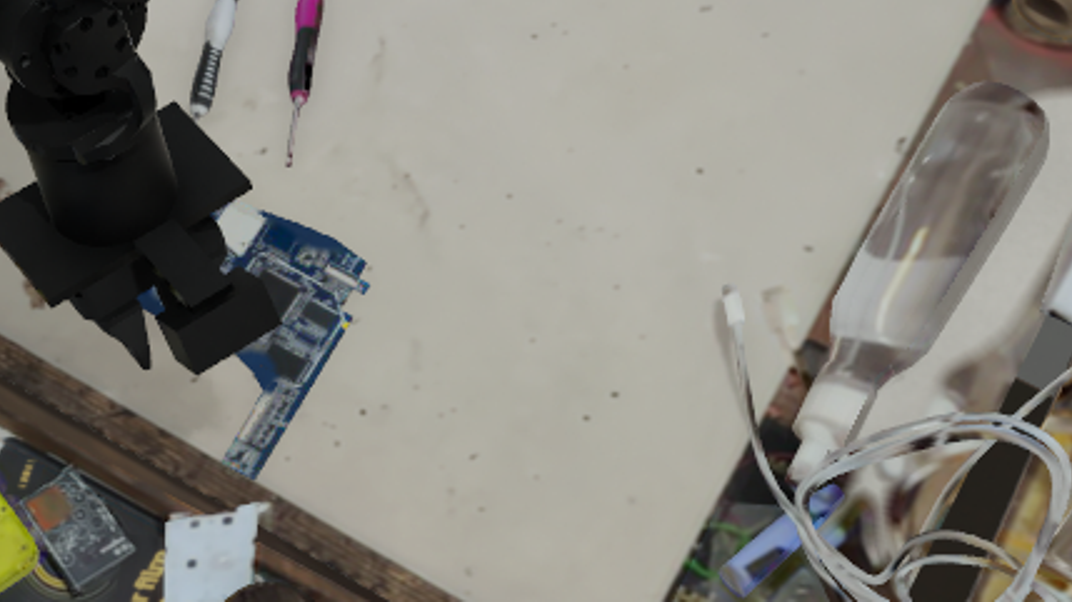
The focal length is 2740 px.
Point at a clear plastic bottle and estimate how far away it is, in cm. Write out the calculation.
Location: (913, 298)
Opposite edges: (867, 238), (964, 294)
Span in the image = sqrt((964 - 867)^2 + (294 - 238)^2) = 112 px
True span ≈ 5.3 cm
Depth = focal length * true span / span in the image = 2740 * 5.3 / 112 = 129.7 cm
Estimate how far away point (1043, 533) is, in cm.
124.4
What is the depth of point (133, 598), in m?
1.26
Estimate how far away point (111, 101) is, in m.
1.14
